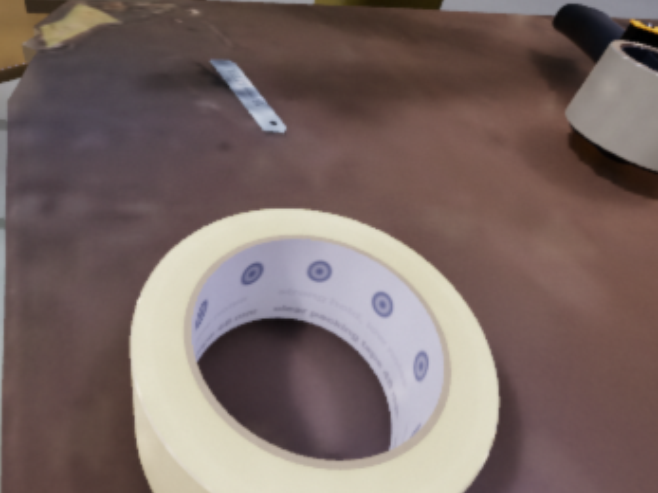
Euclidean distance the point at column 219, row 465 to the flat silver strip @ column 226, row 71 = 28.9 centimeters
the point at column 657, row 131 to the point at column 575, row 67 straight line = 22.5 centimeters
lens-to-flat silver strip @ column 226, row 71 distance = 34.0 centimeters
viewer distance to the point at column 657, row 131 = 31.1 centimeters
